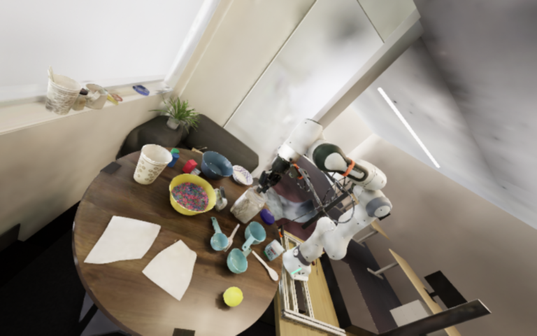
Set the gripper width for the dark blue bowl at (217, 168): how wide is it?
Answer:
around 0.164 m
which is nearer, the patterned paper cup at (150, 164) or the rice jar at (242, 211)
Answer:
the patterned paper cup
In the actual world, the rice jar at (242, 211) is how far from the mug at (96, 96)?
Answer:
around 0.915 m
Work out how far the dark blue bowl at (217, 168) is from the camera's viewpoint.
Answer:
around 0.928 m
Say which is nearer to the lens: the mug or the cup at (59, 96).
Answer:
the cup
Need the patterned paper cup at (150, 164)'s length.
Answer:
around 0.139 m
